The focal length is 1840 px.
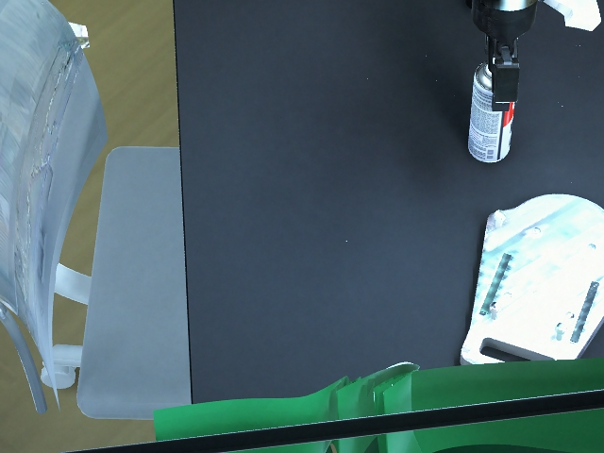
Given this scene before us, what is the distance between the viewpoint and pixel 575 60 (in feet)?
7.980

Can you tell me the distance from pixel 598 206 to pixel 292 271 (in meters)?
0.387

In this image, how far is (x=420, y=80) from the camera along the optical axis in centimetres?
241.7

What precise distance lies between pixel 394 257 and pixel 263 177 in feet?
0.669

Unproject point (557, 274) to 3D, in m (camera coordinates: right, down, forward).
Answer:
(0.306, 0.057, 2.205)

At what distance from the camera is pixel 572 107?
238.5 cm

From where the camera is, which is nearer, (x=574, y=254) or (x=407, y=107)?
(x=574, y=254)

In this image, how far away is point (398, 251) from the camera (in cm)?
225.4

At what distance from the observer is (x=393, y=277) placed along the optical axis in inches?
87.83

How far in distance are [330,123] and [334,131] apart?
15 mm

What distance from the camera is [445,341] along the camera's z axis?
217.6 centimetres

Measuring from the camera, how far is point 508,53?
2.128 metres

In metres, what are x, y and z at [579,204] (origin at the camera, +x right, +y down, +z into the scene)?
(0.343, -0.027, 2.266)

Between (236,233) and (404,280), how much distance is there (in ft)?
0.716

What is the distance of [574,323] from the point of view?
7.096ft

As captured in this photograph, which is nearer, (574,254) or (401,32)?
(574,254)

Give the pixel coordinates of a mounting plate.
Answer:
(575, 253)

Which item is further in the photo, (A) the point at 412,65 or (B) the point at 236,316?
(A) the point at 412,65
